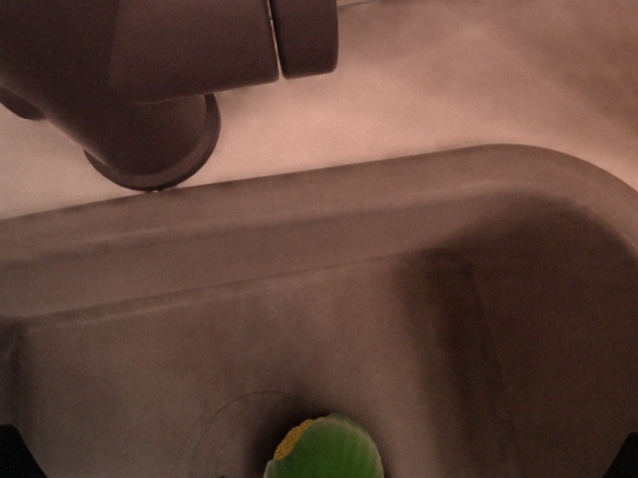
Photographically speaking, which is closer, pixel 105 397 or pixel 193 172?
pixel 193 172

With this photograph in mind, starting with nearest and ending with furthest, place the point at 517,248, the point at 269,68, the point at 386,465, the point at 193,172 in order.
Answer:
the point at 269,68 → the point at 193,172 → the point at 517,248 → the point at 386,465

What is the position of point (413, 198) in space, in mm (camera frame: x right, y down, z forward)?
(23, -10, 105)

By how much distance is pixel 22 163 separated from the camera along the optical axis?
0.11 metres

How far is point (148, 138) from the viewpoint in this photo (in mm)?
91

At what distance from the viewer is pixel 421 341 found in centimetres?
16.4

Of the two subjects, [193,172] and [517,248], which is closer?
[193,172]

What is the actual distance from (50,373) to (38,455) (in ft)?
0.10

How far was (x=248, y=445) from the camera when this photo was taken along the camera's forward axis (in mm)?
158

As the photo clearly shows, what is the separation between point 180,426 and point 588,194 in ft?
0.49

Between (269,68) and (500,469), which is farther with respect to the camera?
(500,469)

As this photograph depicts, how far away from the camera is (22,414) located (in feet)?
0.53

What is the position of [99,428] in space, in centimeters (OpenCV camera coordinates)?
(-8.2, 7.1, 16.0)

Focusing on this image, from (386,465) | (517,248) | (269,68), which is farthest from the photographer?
(386,465)

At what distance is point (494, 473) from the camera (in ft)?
0.51

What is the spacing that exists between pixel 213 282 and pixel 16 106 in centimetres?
9.6

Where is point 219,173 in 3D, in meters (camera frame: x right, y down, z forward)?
(-0.026, -0.017, 0.112)

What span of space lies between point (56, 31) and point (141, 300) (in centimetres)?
12.4

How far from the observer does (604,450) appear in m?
0.12

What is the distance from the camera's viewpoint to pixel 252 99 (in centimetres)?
11.7

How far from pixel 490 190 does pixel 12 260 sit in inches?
4.62

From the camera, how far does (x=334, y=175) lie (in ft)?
0.35

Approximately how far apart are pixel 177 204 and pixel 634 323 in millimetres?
114
